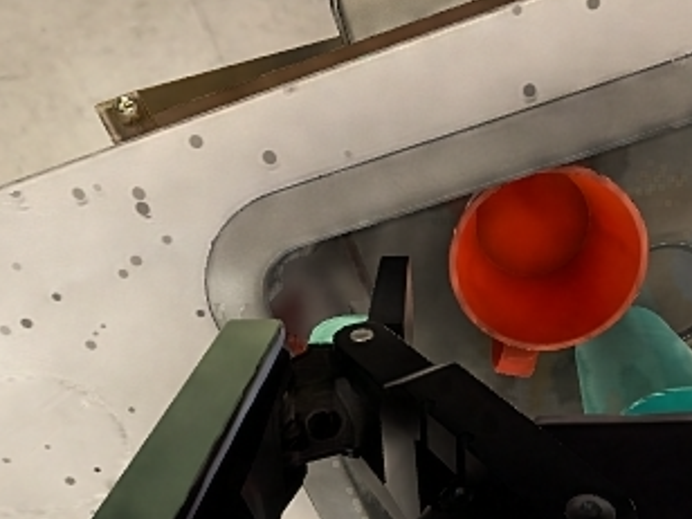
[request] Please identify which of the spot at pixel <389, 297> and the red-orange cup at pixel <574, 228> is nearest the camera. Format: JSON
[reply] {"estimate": "spot at pixel <389, 297>"}
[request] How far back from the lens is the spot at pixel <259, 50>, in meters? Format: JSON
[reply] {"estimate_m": 0.70}
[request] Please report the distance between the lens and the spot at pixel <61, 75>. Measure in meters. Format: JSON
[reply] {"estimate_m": 0.74}
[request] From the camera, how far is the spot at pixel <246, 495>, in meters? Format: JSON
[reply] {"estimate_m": 0.09}
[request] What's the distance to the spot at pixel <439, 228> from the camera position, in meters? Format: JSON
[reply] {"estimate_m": 0.23}
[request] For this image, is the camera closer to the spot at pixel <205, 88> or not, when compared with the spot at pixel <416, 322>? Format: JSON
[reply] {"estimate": true}
